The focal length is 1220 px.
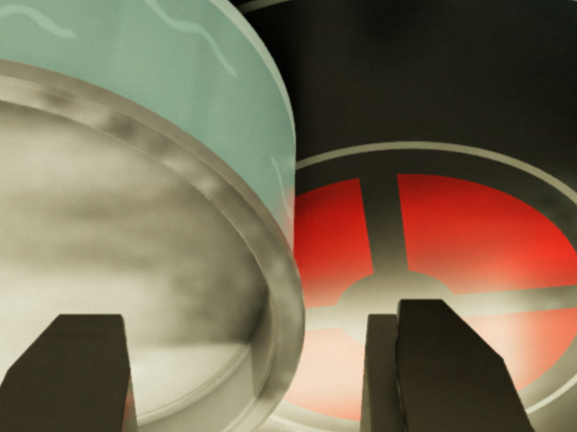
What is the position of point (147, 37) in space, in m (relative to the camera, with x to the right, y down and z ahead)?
(-0.013, -0.017, 0.116)

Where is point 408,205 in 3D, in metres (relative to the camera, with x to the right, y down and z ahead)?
(0.015, -0.001, 0.152)

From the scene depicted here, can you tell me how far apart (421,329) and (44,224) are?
0.134 feet

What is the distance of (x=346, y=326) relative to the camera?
16.9cm

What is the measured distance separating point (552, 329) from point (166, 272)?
6.4 centimetres

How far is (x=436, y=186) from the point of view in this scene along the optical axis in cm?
15.0

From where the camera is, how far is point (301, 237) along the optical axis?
0.514 feet

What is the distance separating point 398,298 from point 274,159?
0.148 ft

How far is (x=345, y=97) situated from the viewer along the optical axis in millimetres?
141

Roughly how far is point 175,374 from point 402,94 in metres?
0.042

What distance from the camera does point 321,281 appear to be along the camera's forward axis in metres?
0.162

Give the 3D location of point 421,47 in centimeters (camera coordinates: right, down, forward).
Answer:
(1.5, -1.9, 13.6)

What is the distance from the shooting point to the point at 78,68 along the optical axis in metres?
0.108

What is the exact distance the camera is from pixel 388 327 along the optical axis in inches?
4.37

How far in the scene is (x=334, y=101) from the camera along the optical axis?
0.464 ft

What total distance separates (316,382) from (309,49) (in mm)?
59

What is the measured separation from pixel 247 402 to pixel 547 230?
4.7 cm

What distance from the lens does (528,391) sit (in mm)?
178
